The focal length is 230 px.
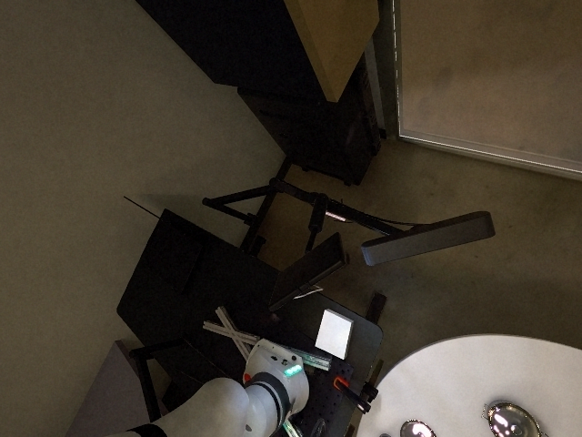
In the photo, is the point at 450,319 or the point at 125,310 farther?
the point at 450,319

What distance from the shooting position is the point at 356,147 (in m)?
1.332

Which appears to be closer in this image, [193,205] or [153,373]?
[193,205]

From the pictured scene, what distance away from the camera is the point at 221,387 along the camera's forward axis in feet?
1.378

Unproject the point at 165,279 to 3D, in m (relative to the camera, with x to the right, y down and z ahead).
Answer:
(-0.589, 0.285, 1.104)

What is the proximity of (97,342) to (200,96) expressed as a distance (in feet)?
4.625

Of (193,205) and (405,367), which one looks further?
(193,205)

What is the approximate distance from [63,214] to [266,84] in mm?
972

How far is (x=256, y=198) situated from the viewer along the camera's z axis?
6.060ft

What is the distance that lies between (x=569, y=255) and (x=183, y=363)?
1.870m

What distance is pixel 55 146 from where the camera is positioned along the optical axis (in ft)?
2.775

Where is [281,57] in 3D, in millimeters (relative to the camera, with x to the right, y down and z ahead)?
(-31, -521, 761)

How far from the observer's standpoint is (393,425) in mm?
707

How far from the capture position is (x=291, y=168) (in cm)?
200.2

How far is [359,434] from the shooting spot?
0.737 m

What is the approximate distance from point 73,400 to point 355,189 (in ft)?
6.839

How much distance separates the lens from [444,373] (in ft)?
2.249
